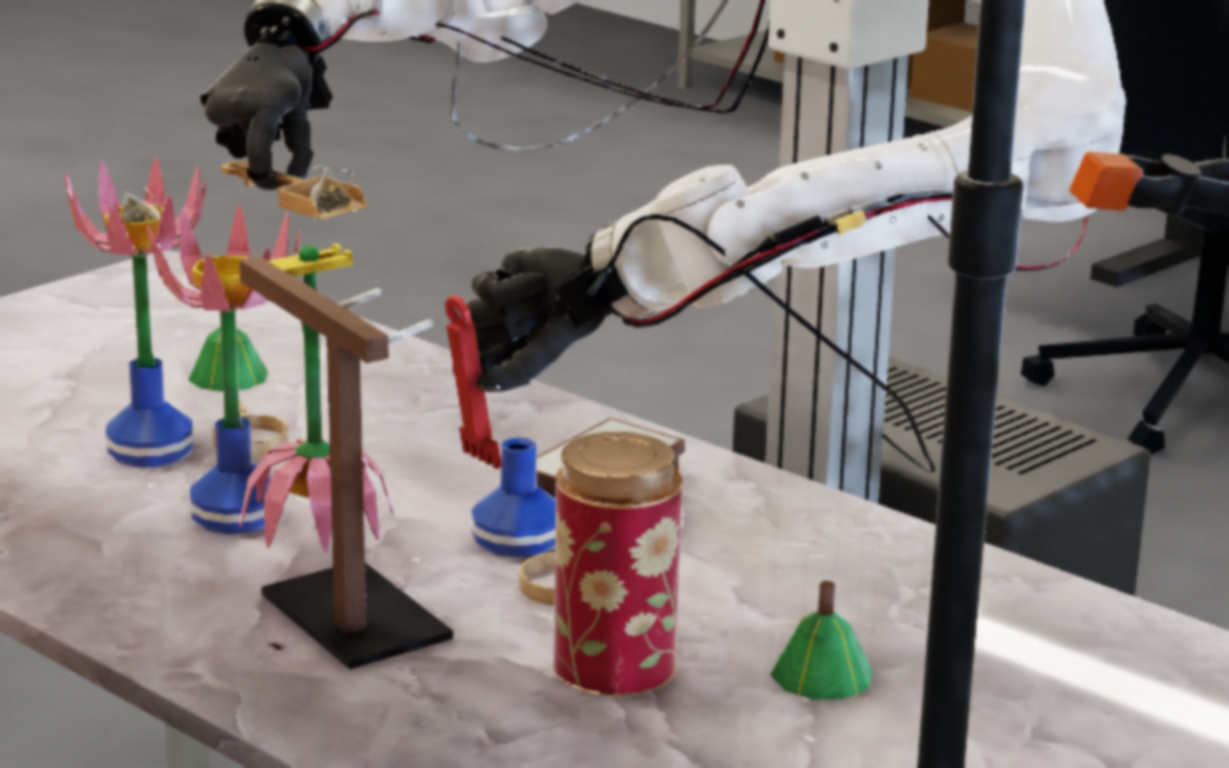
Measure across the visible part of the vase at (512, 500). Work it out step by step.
Physical span ≈ 10.8 cm
Opposite edges: (512, 438), (512, 556)
Apparent span = 556 − 438 = 118 px
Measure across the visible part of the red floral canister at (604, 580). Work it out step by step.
Physical span ≈ 9.9 cm
Opposite edges: (555, 580), (678, 582)
Apparent span = √((678 − 555)² + (582 − 580)²) = 123 px
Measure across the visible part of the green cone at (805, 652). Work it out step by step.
Physical span ≈ 7.4 cm
Opposite edges: (772, 667), (854, 631)
Apparent span = √((854 − 772)² + (667 − 631)²) = 90 px
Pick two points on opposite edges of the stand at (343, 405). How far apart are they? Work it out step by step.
Physical span ≈ 37.1 cm
Opposite edges: (332, 243), (361, 667)
Apparent span = √((361 − 332)² + (667 − 243)²) = 425 px
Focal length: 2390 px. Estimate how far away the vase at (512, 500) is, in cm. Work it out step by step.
Distance from the camera = focal length × physical span ÷ apparent span = 2390 × 10.8 ÷ 118 = 218.7 cm
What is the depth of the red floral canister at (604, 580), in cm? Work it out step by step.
Distance from the camera = focal length × physical span ÷ apparent span = 2390 × 9.9 ÷ 123 = 192.4 cm
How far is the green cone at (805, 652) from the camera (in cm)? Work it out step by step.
Distance from the camera = focal length × physical span ÷ apparent span = 2390 × 7.4 ÷ 90 = 196.5 cm
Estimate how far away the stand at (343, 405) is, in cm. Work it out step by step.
Distance from the camera = focal length × physical span ÷ apparent span = 2390 × 37.1 ÷ 425 = 208.6 cm
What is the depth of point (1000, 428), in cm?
269.6
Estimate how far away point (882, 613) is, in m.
2.079
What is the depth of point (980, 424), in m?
1.198
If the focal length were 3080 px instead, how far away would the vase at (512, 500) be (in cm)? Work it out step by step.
Distance from the camera = focal length × physical span ÷ apparent span = 3080 × 10.8 ÷ 118 = 281.9 cm
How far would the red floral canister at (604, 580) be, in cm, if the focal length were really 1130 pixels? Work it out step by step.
Distance from the camera = focal length × physical span ÷ apparent span = 1130 × 9.9 ÷ 123 = 91.0 cm
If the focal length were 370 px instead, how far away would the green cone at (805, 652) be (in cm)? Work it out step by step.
Distance from the camera = focal length × physical span ÷ apparent span = 370 × 7.4 ÷ 90 = 30.4 cm
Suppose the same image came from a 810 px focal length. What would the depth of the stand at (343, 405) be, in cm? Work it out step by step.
Distance from the camera = focal length × physical span ÷ apparent span = 810 × 37.1 ÷ 425 = 70.7 cm
